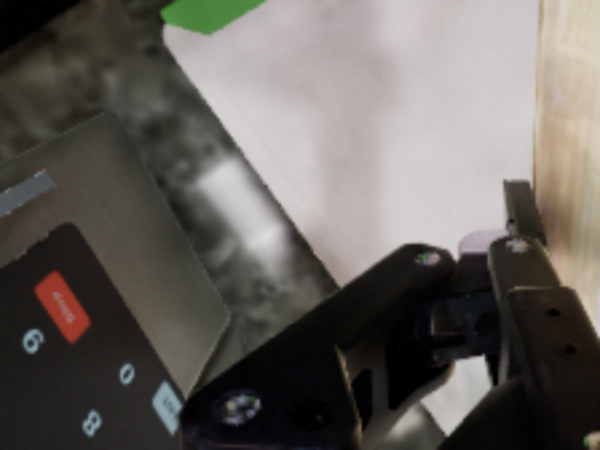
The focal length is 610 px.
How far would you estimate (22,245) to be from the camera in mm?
190

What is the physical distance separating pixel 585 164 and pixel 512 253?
0.047 metres

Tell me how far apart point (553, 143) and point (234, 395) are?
10.0cm

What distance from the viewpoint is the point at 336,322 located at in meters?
0.101

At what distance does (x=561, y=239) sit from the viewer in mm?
154

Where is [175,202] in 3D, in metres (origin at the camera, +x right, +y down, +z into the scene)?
(-0.050, -0.011, 0.278)

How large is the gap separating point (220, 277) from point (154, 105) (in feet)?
0.262

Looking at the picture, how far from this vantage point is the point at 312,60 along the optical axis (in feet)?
0.758

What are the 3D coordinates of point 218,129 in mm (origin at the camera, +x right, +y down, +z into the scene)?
(-31, -39, 260)

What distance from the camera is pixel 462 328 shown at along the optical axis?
117mm

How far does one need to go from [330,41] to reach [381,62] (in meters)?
0.020

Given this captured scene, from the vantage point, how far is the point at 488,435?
0.079 m

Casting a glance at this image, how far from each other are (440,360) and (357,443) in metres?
0.042

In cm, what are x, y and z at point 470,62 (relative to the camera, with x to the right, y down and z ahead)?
(6.4, -6.1, 21.9)

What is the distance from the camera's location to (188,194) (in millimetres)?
275

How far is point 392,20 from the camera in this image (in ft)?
0.717

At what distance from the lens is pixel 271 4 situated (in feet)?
0.739

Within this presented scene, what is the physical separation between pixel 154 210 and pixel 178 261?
2.2 cm
